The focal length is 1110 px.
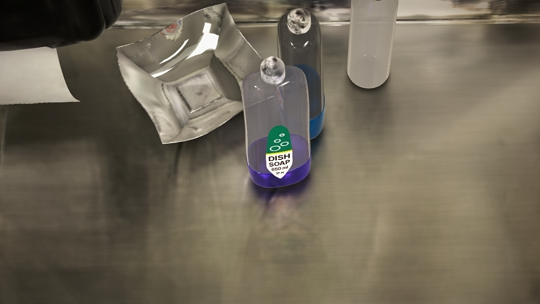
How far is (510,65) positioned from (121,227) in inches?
23.19

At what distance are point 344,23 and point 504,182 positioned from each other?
33.0cm

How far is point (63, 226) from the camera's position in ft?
4.826

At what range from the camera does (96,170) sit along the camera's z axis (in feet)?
4.945

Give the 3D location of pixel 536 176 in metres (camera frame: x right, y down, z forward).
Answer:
(0.358, 0.032, 1.483)

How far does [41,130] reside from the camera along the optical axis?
5.047 ft

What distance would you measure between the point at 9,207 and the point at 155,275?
22.5 centimetres

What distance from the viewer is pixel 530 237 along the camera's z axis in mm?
1443

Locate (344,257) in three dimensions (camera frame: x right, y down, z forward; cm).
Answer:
(9.7, 13.8, 143.8)

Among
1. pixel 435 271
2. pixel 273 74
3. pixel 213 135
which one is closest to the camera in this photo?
pixel 273 74

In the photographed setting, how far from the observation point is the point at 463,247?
1.440 m

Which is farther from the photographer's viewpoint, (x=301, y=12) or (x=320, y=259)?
(x=320, y=259)

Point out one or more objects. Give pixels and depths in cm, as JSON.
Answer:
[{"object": "translucent bottle", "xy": [373, 22], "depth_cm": 139.9}, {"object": "silver tray", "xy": [215, 62], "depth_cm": 157.3}, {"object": "dish soap bottle", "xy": [266, 104], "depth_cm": 129.3}]

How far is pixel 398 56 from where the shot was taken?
1.575 m

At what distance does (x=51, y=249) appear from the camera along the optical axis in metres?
1.456

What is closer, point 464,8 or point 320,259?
point 320,259

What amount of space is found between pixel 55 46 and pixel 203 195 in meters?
0.297

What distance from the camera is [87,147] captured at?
59.99 inches
